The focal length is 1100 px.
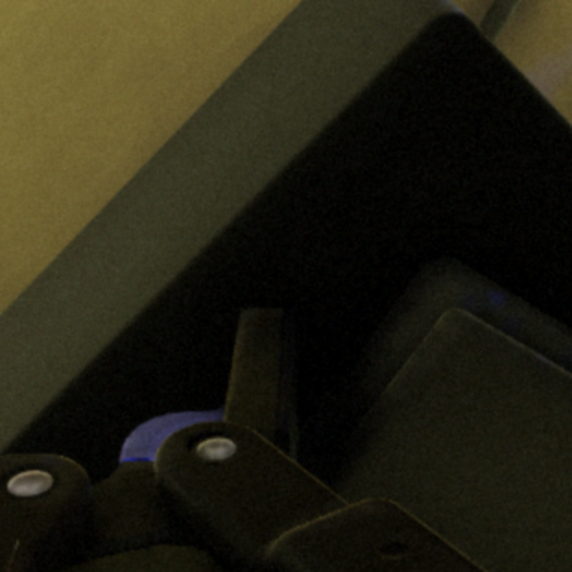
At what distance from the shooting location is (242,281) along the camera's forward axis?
0.518ft

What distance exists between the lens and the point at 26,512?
0.106m

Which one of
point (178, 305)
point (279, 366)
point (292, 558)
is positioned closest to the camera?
point (292, 558)

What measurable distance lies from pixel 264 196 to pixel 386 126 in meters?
0.020

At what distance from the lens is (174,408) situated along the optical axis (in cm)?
16.6

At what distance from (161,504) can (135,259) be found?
0.077 m

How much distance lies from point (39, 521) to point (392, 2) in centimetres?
10.0

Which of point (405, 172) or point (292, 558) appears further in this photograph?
point (405, 172)

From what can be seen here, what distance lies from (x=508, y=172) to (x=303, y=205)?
0.029 metres

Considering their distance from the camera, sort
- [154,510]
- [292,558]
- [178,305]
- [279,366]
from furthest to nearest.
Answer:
1. [178,305]
2. [279,366]
3. [154,510]
4. [292,558]

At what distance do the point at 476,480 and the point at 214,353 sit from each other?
1.66 inches

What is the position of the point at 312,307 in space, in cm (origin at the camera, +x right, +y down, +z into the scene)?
(0.4, 0.3, 16.0)

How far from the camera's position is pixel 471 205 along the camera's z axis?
0.509 feet

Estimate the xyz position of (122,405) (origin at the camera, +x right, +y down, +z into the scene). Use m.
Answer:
(-0.024, 0.018, 0.165)

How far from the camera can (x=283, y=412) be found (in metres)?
0.128

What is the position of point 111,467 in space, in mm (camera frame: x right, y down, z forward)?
(-26, 28, 170)

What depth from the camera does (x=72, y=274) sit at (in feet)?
0.720

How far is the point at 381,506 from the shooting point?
0.321ft

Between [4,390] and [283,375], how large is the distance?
79mm

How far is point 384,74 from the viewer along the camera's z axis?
14.9cm

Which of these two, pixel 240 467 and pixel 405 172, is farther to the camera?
pixel 405 172

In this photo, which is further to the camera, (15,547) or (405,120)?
(405,120)

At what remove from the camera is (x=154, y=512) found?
11.5 cm
